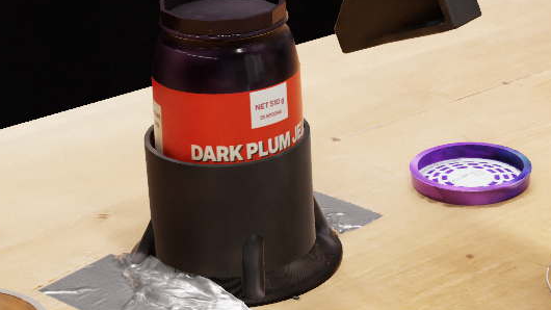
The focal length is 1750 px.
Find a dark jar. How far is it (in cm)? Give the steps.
Pixel: (245, 83)
Edges: (151, 77), (300, 69)
Span in pixels = √((300 − 151)² + (77 − 69)²) = 149 px
Actual span ≈ 7.0 cm
Depth = focal length × actual span / span in pixels = 1750 × 7.0 / 149 = 82.2 cm
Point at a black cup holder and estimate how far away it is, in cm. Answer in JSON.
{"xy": [262, 213], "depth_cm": 82.4}
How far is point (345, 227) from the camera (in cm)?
89.9
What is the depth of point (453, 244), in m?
0.879
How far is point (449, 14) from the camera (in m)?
0.693
